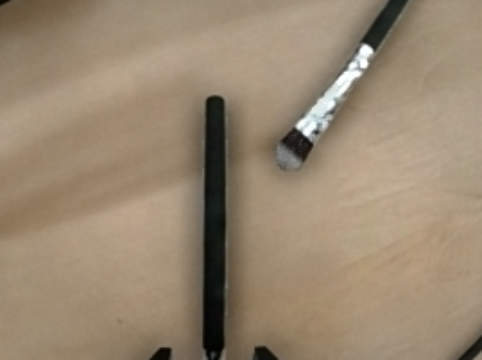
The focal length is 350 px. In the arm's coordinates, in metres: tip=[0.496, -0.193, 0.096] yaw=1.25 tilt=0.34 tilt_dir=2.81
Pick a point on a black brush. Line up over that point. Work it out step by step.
Black brush: pixel (289, 160)
Where the gripper would land: (211, 347)
Offset right in the image ~ 0.025 m
Offset up in the image ~ 0.065 m
Image right, in the arm's axes = (cos(yaw), sin(yaw)) = (cos(1.25), sin(1.25)) = (0.315, 0.949)
Image up, in the arm's axes = (-sin(yaw), cos(yaw)) = (-0.949, 0.315)
Move = offset right * image right + offset up * image up = 0.025 * (0.315, 0.949) + 0.065 * (-0.949, 0.315) = (-0.054, 0.044) m
Goal = tip + move = (0.496, -0.193) + (-0.054, 0.044) = (0.442, -0.149) m
Distance to move = sqrt((-0.054)**2 + 0.044**2) = 0.070 m
Lined up to begin with (within 0.02 m)? 0.070 >= 0.02, so no
